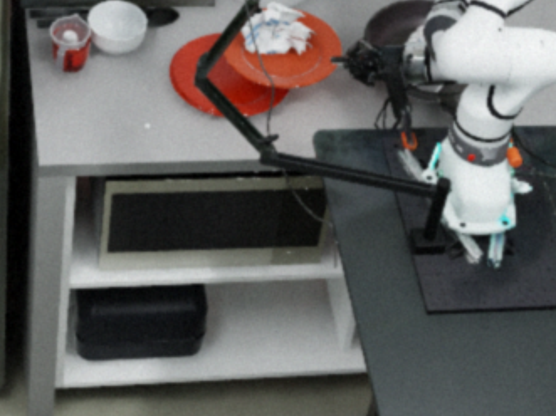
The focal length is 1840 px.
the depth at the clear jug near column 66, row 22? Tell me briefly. Somewhere near 3.99 metres.
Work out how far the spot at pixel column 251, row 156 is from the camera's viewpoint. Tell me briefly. Close to 3.90 metres.
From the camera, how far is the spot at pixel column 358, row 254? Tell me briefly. Approximately 3.57 metres.
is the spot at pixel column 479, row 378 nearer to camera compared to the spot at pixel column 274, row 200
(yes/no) yes
